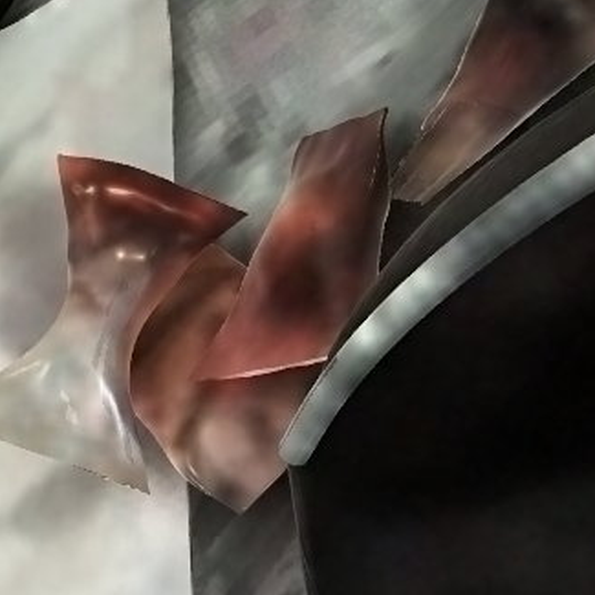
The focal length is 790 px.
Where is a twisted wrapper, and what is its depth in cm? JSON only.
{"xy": [136, 220], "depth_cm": 14.6}
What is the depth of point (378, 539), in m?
0.071
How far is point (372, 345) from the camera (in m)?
0.061
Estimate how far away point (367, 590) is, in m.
0.073
